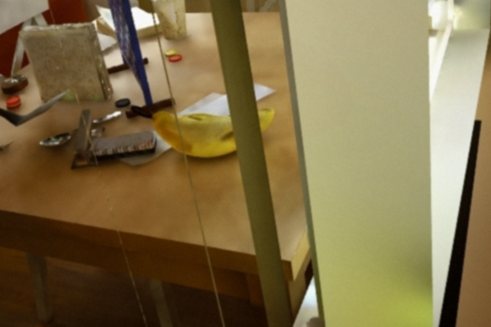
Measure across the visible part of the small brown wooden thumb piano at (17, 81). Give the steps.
Actual size ≈ 6.6 cm
Opposite edges: (1, 90), (27, 77)
Size in the image = √((27 − 1)² + (90 − 77)²) = 29 px
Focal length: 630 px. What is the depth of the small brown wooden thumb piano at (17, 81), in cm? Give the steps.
Depth = focal length × actual size ÷ size in the image = 630 × 6.6 ÷ 29 = 143.4 cm
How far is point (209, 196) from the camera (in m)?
0.965
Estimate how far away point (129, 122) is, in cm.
123.3
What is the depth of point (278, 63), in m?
1.362
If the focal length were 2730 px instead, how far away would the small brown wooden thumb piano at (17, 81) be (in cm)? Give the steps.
Depth = focal length × actual size ÷ size in the image = 2730 × 6.6 ÷ 29 = 621.3 cm
